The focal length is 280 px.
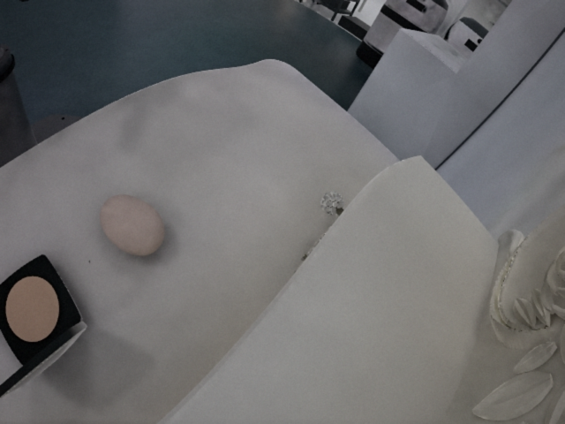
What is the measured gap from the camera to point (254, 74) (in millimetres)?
404

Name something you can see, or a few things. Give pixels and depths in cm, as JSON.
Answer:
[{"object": "beige makeup sponge", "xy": [127, 221], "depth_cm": 18.7}, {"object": "black makeup compact", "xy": [33, 337], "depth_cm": 13.4}]

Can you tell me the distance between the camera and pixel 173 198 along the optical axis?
250 millimetres

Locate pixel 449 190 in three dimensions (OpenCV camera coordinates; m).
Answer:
(0.165, -0.021, 0.247)

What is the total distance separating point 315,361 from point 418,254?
11.0 centimetres

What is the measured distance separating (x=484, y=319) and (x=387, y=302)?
0.101 meters

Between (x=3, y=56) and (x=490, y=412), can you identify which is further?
(x=3, y=56)

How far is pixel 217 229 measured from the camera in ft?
0.820

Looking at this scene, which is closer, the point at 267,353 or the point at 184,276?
the point at 267,353

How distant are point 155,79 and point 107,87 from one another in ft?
0.962

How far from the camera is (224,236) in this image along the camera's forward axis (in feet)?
0.816

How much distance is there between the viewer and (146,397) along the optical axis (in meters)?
0.157

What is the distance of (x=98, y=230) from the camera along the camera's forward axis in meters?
0.208

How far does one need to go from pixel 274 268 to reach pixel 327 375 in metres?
0.133

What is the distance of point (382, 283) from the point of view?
16.2 cm

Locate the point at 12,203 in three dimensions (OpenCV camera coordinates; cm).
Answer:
(-25.5, -0.8, 18.3)

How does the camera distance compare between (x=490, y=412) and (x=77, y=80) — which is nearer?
(x=490, y=412)

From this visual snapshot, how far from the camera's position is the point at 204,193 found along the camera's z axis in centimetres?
26.4
